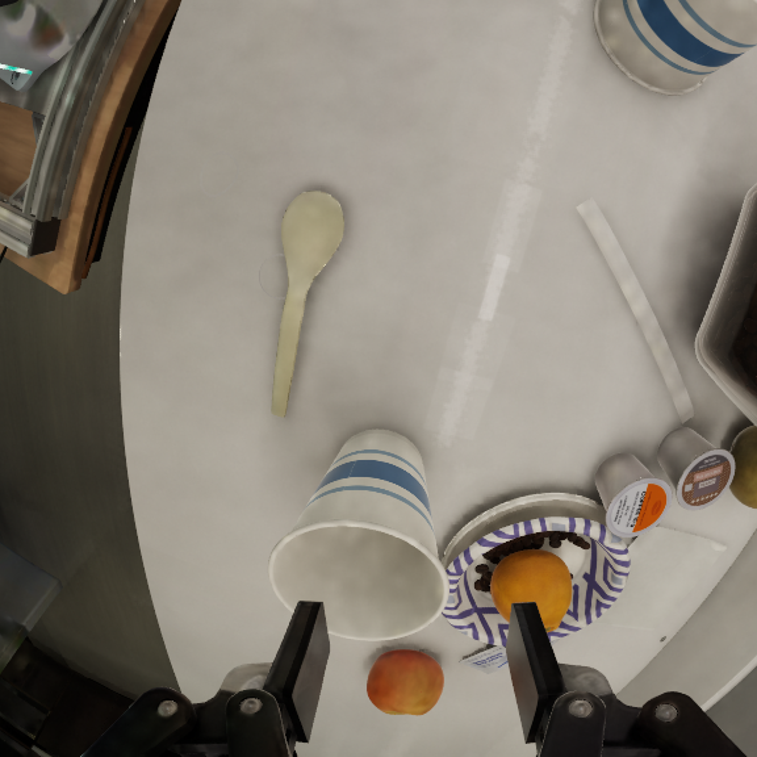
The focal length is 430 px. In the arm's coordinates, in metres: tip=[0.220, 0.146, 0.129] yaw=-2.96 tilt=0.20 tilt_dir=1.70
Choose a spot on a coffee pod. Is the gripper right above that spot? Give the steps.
Coffee pod: at (620, 488)
Spot straight below the gripper: (424, 398)
Gap right in the image ≈ 0.128 m
Gap up in the image ≈ -0.046 m
Image right, in the arm's axes = (cos(yaw), sin(yaw)) = (cos(-2.96), sin(-2.96)) = (-0.984, -0.181)
Image up, in the arm's axes = (-sin(yaw), cos(yaw)) = (0.181, -0.984)
Move = gap right × image right + gap up × image up = 0.128 × (-0.984, -0.181) + (-0.046) × (0.181, -0.984) = (-0.134, 0.022) m
New position = tip + move = (0.220, 0.146) + (-0.134, 0.022) = (0.086, 0.168) m
Length of the move = √((-0.134)² + 0.022²) = 0.136 m
Lined up (within 0.02 m)? 0.136 ≥ 0.02, so no
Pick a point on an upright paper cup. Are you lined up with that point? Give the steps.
Upright paper cup: at (369, 517)
Spot straight below the gripper: (424, 398)
Gap right in the image ≈ -0.023 m
Gap up in the image ≈ -0.012 m
Image right, in the arm's axes = (cos(yaw), sin(yaw)) = (cos(-2.96), sin(-2.96)) = (-0.984, -0.181)
Image up, in the arm's axes = (-sin(yaw), cos(yaw)) = (0.181, -0.984)
Move = gap right × image right + gap up × image up = -0.023 × (-0.984, -0.181) + (-0.012) × (0.181, -0.984) = (0.020, 0.016) m
New position = tip + move = (0.220, 0.146) + (0.020, 0.016) = (0.240, 0.162) m
Length of the move = √(0.020² + 0.016²) = 0.026 m
Lined up (within 0.02 m)? 0.026 ≥ 0.02, so no
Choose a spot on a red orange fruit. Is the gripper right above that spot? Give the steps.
Red orange fruit: at (414, 685)
Spot straight below the gripper: (424, 398)
Gap right in the image ≈ -0.008 m
Gap up in the image ≈ -0.270 m
Image right, in the arm's axes = (cos(yaw), sin(yaw)) = (cos(-2.96), sin(-2.96)) = (-0.984, -0.181)
Image up, in the arm's axes = (-sin(yaw), cos(yaw)) = (0.181, -0.984)
Move = gap right × image right + gap up × image up = -0.008 × (-0.984, -0.181) + (-0.270) × (0.181, -0.984) = (-0.041, 0.267) m
New position = tip + move = (0.220, 0.146) + (-0.041, 0.267) = (0.179, 0.413) m
Length of the move = √((-0.041)² + 0.267²) = 0.270 m
Lined up (within 0.02 m)? 0.270 ≥ 0.02, so no
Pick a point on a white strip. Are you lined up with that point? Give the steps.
White strip: at (649, 326)
Spot straight below the gripper: (424, 398)
Gap right in the image ≈ 0.147 m
Gap up in the image ≈ 0.052 m
Image right, in the arm's axes = (cos(yaw), sin(yaw)) = (cos(-2.96), sin(-2.96)) = (-0.984, -0.181)
Image up, in the arm's axes = (-sin(yaw), cos(yaw)) = (0.181, -0.984)
Move = gap right × image right + gap up × image up = 0.147 × (-0.984, -0.181) + 0.052 × (0.181, -0.984) = (-0.135, -0.078) m
New position = tip + move = (0.220, 0.146) + (-0.135, -0.078) = (0.085, 0.068) m
Length of the move = √((-0.135)² + (-0.078)²) = 0.156 m
Lined up (within 0.02 m)? 0.156 ≥ 0.02, so no
